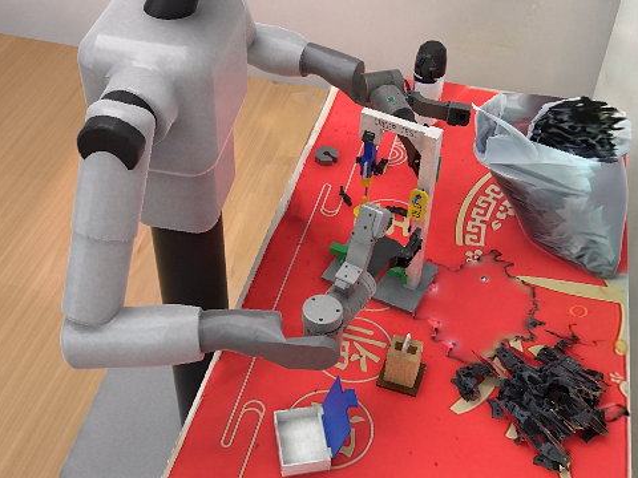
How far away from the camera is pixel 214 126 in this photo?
1277mm

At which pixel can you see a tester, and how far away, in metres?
(419, 280), 1.583 metres

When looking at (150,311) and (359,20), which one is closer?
(150,311)

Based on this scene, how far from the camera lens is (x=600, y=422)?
133.8cm

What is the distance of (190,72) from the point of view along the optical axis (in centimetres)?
119.0

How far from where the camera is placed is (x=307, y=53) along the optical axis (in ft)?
5.538

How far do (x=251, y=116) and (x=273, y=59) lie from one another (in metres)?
1.605

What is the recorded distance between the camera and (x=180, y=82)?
119.4 centimetres

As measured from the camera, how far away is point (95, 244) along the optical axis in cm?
115.0

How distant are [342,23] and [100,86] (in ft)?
6.972

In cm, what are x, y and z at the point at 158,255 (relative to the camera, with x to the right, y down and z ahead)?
(-29.1, 3.0, 156.8)

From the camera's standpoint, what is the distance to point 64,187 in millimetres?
2969

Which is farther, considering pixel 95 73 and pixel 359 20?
pixel 359 20

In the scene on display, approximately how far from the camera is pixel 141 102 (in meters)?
1.144

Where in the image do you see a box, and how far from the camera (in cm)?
(330, 426), 131.4 cm

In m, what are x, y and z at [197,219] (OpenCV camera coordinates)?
(-0.202, -0.032, 1.431)

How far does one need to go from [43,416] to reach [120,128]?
1.436m

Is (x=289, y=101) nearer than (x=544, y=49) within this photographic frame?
No

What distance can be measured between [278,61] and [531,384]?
0.796 m
